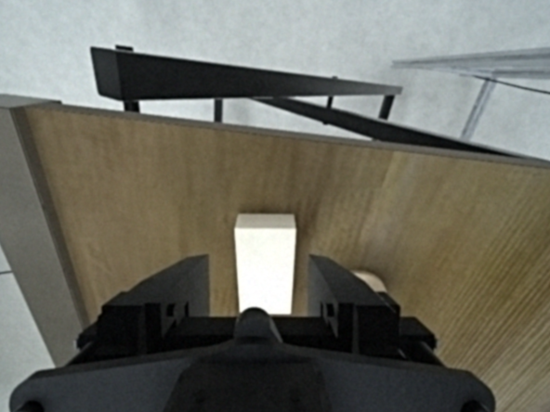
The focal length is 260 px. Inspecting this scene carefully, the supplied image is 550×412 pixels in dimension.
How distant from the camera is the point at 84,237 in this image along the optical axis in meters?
0.146

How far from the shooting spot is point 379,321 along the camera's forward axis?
0.063 meters

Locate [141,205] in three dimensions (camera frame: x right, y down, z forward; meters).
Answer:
(-0.071, 0.000, 0.137)

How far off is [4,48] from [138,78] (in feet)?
3.245

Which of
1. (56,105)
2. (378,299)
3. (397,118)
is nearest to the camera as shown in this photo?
(378,299)

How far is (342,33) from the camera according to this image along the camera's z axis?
0.705 metres

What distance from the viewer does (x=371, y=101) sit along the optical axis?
786 mm

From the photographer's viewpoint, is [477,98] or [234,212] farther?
[477,98]

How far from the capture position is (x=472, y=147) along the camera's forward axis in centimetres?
23.3

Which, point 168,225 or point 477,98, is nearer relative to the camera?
point 168,225

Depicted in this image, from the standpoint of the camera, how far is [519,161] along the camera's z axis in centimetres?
13.3

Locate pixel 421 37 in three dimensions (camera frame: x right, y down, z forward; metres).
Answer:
(0.399, -0.460, 0.711)

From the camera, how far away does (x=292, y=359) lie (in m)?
0.054

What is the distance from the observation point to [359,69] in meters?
0.745

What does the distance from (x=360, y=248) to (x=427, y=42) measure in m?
0.826

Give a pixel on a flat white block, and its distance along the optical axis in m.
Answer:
(262, 234), 0.128 m

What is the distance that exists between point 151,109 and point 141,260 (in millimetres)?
779

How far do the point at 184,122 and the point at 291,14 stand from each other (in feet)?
2.420
